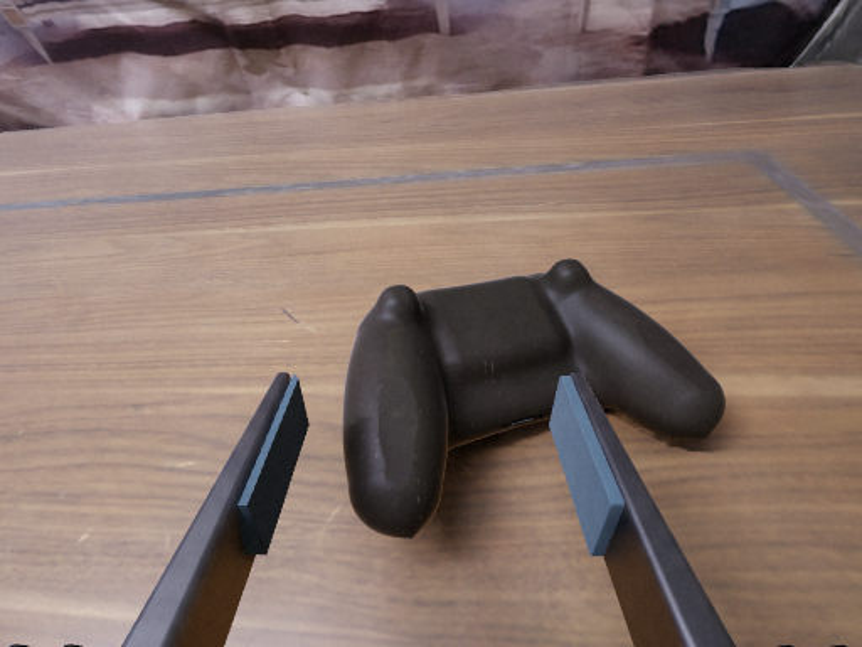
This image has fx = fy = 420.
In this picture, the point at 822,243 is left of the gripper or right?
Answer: right
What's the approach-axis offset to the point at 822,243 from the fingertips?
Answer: 17 cm
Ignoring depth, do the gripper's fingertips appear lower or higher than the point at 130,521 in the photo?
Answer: higher
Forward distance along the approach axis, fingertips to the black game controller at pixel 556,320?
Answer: 7 cm
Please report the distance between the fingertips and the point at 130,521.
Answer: 16 cm
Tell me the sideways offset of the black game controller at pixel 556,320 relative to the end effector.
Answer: 6 cm right
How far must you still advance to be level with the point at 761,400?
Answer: 5 cm
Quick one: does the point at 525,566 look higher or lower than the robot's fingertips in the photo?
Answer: lower
